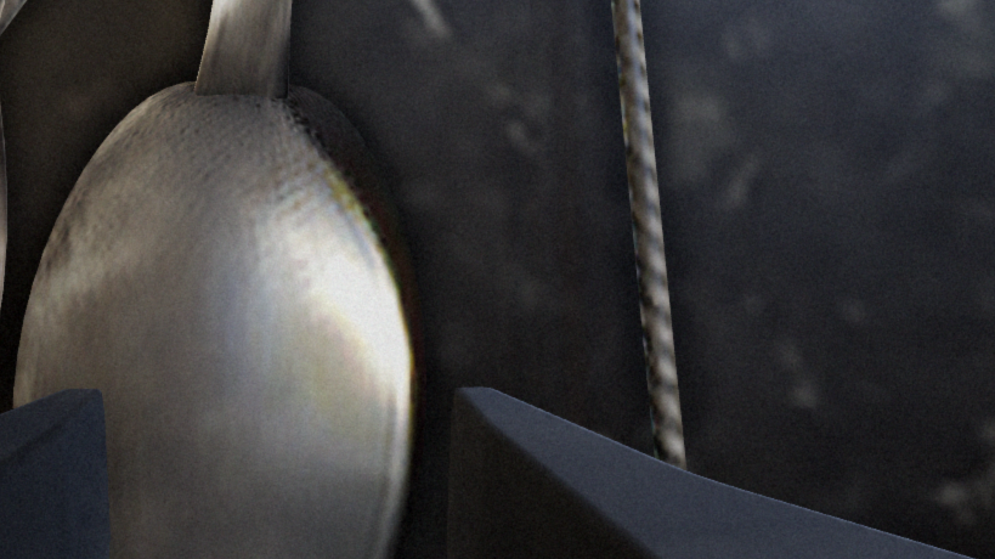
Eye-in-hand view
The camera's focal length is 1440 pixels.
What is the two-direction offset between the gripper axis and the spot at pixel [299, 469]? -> right: 1 mm, then down: 12 mm
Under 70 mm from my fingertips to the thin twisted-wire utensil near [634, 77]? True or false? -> true
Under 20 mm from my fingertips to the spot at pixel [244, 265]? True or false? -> false
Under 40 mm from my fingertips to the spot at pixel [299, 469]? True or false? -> true
